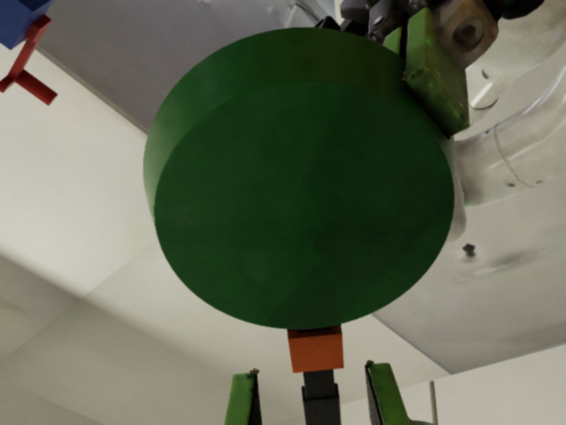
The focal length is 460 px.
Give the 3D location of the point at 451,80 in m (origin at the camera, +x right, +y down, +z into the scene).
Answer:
(0.047, -0.037, 0.128)

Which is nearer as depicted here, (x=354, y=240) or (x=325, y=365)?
(x=354, y=240)

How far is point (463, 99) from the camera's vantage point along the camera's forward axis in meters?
0.130

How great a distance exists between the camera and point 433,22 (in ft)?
0.443

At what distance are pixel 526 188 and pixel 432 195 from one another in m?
0.625

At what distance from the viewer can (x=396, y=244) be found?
0.140 metres

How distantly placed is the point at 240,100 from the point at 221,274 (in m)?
0.057

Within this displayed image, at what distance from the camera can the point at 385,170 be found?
12.6 centimetres

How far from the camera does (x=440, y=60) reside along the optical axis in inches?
4.99

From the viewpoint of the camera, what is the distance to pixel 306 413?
0.732 feet

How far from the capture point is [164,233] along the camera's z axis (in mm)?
135

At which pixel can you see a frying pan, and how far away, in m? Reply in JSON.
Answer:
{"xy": [302, 223], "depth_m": 0.135}

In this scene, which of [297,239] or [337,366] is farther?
[337,366]

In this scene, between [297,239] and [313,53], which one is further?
[297,239]

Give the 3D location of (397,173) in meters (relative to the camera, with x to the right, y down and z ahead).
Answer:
(0.032, -0.011, 0.126)

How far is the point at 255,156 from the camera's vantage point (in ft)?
0.401

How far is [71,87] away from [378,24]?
1.961m
